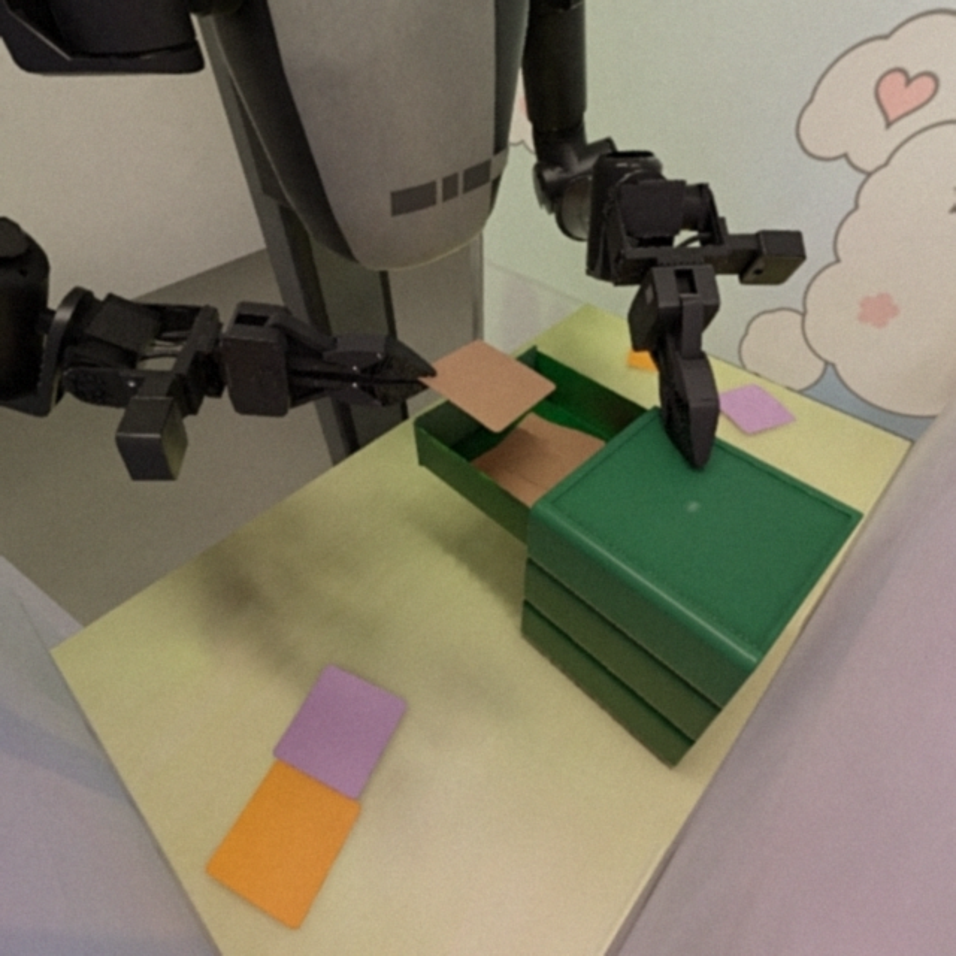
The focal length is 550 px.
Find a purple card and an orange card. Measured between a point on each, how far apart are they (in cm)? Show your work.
Purple card: at (345, 726), depth ≈ 54.7 cm
Orange card: at (318, 822), depth ≈ 49.4 cm
Offset in the image plane ≈ 6.3 cm
Depth offset = 54.7 - 49.4 = 5.3 cm
Straight-line distance = √(offset in the image plane² + depth offset²) = √(6.3² + 5.3²) = 8.2 cm
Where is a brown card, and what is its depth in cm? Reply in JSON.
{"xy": [504, 398], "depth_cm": 49.3}
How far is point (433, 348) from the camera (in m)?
2.283
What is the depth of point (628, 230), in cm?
52.5
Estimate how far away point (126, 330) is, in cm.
43.7
